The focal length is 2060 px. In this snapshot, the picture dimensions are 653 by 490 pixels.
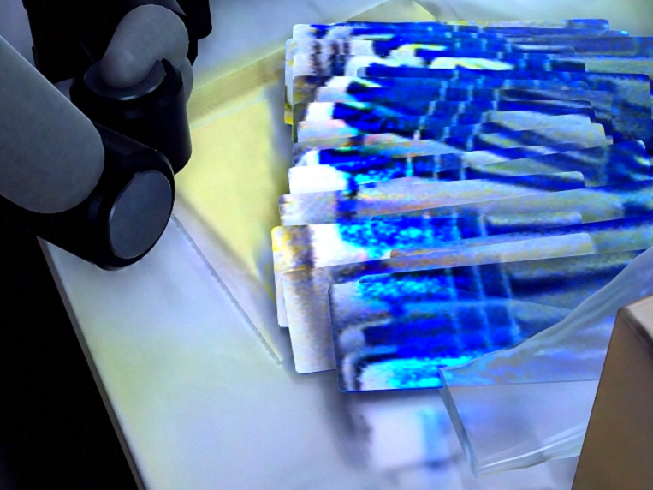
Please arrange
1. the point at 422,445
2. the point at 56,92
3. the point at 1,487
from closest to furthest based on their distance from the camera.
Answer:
the point at 56,92, the point at 422,445, the point at 1,487

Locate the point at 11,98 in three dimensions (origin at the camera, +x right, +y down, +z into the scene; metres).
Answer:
(-0.138, -0.064, 0.906)

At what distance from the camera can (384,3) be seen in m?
1.227

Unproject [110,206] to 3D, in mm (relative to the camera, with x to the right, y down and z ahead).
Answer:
(-103, -18, 991)

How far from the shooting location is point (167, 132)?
3.443ft

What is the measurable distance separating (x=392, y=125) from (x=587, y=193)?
0.113m

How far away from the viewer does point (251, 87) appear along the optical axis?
3.868 feet

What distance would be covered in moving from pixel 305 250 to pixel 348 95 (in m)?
0.109

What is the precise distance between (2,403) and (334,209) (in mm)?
875

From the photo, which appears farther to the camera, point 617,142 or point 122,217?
point 617,142

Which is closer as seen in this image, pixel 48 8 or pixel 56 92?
pixel 56 92

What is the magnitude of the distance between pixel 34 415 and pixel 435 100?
849 millimetres

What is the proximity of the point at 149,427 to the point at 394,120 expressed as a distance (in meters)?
0.224

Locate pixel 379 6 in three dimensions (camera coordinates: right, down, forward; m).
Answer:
(0.032, -0.142, 1.226)

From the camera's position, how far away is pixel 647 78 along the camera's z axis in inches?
45.50

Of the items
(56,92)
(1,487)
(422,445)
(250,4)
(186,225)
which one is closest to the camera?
(56,92)

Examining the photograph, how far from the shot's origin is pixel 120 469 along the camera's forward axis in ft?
6.068

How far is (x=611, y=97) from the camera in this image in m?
1.151

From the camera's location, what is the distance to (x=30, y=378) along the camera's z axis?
191.1 centimetres

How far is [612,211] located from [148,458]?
0.923 feet

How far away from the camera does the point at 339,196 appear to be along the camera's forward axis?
1.090 meters

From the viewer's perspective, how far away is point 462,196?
1095mm

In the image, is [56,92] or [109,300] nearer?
[56,92]
